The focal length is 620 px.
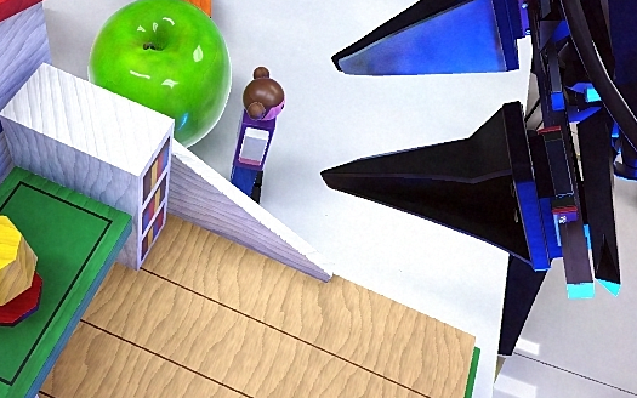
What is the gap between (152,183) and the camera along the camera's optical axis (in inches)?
8.53

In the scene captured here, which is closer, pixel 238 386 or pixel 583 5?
pixel 583 5

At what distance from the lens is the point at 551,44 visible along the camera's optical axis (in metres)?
0.214

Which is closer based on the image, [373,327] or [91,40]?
[373,327]

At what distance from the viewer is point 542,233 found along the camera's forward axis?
0.660ft

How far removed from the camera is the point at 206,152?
0.361 metres

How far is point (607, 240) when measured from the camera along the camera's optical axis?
7.27 inches

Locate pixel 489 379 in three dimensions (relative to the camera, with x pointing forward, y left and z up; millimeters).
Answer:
(335, -89, -94)

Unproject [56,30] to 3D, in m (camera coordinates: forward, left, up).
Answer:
(0.378, 0.164, 0.105)

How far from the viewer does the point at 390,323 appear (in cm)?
27.6

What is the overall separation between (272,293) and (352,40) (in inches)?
9.07

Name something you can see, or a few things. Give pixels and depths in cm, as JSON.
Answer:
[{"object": "white toy furniture", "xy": [57, 129], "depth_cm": 19.6}, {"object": "doll", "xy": [246, 152], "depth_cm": 29.8}, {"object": "lamp", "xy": [4, 277], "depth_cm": 16.4}]

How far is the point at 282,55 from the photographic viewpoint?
41.4cm

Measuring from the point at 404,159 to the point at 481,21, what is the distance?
7.6 centimetres

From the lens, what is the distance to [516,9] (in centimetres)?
25.1

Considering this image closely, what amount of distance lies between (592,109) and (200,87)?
17.6 centimetres

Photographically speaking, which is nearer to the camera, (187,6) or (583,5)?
(583,5)

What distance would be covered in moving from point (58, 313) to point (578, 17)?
0.565ft
